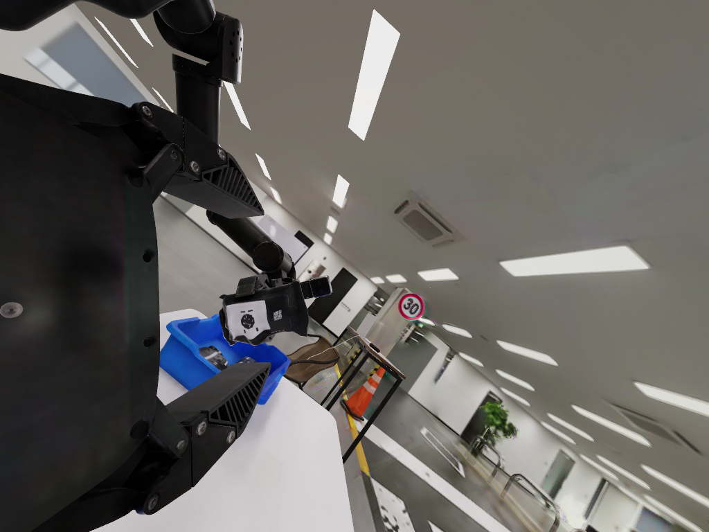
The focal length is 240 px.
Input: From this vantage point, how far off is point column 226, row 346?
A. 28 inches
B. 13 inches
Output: A.
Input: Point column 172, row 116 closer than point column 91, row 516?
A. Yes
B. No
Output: B.
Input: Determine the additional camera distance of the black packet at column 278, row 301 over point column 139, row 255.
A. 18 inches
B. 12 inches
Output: B.
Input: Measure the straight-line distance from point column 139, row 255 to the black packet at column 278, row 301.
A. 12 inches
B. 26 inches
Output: A.
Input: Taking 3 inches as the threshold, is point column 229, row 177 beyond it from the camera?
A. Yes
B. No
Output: A.
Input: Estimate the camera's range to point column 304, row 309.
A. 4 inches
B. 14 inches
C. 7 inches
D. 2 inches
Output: B.
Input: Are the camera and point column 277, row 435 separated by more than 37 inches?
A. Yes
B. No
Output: B.
